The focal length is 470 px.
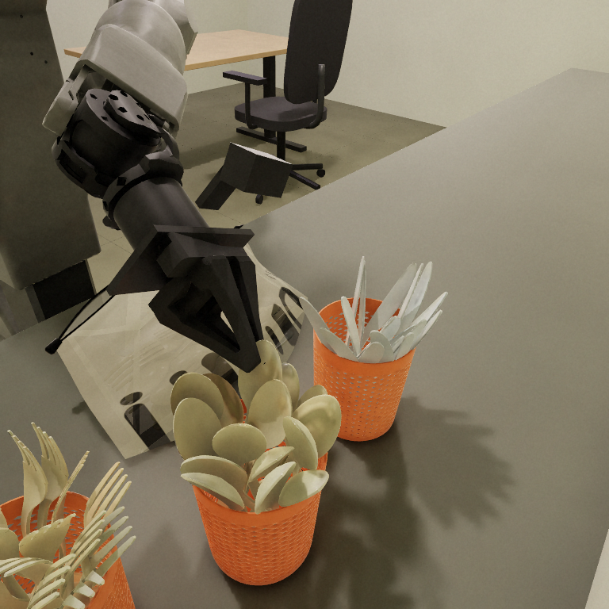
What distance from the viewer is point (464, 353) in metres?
0.56

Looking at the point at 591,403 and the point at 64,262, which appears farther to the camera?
the point at 64,262

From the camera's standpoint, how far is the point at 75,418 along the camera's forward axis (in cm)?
46.3

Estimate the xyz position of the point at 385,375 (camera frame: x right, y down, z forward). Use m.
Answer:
(0.068, 0.059, 0.394)

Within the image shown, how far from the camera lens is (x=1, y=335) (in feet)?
3.63

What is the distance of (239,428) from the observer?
0.29 m

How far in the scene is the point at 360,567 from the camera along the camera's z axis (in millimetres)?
360

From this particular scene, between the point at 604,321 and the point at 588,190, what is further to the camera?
the point at 588,190

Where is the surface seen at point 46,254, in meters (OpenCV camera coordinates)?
(-0.435, -0.085, 0.798)

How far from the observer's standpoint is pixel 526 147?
117.5 centimetres

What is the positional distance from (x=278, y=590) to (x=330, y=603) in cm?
3.8

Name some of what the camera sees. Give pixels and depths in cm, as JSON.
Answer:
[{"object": "fork", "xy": [33, 480], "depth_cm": 27.8}, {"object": "orange cup", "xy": [228, 544], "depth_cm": 31.1}, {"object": "spoon", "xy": [266, 463], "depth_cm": 26.9}]

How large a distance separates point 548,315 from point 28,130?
78.3 centimetres

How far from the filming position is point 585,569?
1.194 feet

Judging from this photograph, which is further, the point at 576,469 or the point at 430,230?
the point at 430,230

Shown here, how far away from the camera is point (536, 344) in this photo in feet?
1.89

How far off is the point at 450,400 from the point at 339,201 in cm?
49.4

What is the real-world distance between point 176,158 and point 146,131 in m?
0.03
